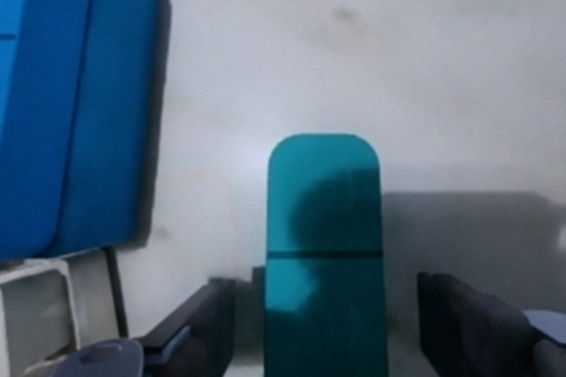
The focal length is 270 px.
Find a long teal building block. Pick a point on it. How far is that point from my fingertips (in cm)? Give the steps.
Where the fingertips would meet: pixel (326, 311), depth ≈ 9.1 cm
Long teal building block: pixel (305, 309), depth ≈ 6.5 cm
Forward = object depth - fingertip depth = 6.5 - 9.1 = -2.6 cm
Right of the fingertips ≈ -0.6 cm
Down from the fingertips ≈ -1.5 cm
Total distance = √(forward² + right² + down²) = √((-2.6)² + (-0.6)² + (-1.5)²) = 3.1 cm
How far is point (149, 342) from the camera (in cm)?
5.2
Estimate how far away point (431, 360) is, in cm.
7.7
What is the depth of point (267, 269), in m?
0.066
